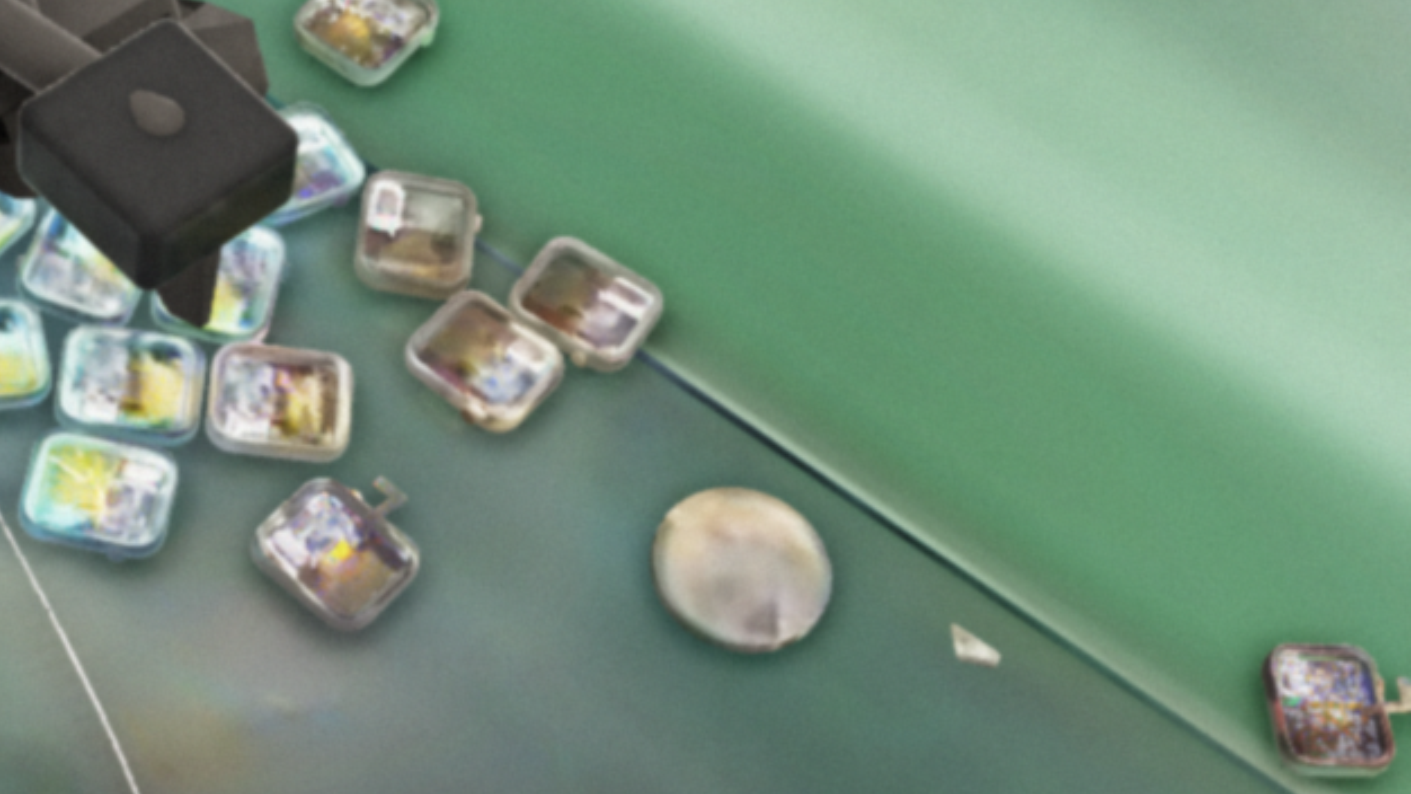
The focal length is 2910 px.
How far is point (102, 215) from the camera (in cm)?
57.3
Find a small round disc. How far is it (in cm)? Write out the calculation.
Position in the image: (722, 540)
Edges: (658, 529), (822, 611)
Span in pixels = sqrt((822 - 658)^2 + (611 - 529)^2) = 183 px
Real span: about 5.6 cm
Depth = focal length * real span / span in pixels = 2910 * 5.6 / 183 = 89.0 cm
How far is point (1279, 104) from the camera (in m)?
1.037
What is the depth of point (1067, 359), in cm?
96.5
